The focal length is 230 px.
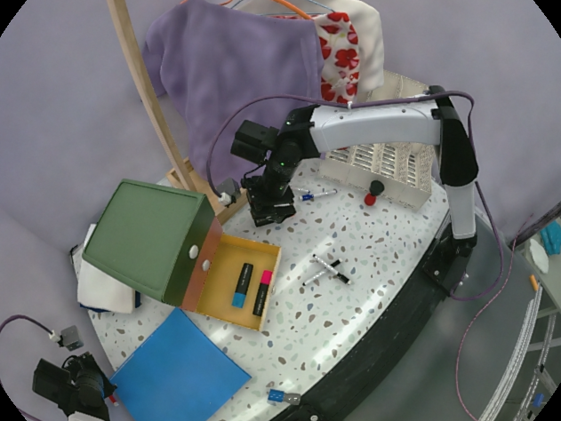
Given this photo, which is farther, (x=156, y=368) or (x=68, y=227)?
(x=68, y=227)

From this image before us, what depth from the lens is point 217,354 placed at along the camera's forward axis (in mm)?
400

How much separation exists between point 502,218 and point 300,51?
0.836 m

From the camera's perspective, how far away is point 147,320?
44.3cm

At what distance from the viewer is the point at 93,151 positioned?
439mm

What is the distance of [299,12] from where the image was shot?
29.9 centimetres

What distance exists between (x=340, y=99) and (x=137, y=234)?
0.531m

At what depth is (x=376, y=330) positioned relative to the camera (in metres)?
0.433

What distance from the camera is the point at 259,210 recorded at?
444mm

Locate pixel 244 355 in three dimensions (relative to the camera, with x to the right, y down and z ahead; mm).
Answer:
(-76, 312, 415)

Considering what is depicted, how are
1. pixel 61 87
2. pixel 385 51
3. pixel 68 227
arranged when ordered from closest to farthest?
pixel 61 87, pixel 68 227, pixel 385 51

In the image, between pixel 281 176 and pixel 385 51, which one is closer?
pixel 281 176

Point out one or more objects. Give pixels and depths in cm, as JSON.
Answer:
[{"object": "blue capped black highlighter", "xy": [240, 289], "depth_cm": 47.1}, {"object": "blue folder", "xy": [179, 390], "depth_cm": 34.8}, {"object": "white compartment organizer", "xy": [340, 170], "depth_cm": 59.7}]

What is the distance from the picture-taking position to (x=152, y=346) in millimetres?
403

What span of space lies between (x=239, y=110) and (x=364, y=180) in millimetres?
394

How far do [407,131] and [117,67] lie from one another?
59.5 cm

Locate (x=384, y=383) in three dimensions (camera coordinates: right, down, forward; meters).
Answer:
(0.232, 0.385, 0.365)

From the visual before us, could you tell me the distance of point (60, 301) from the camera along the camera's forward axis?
0.367 metres
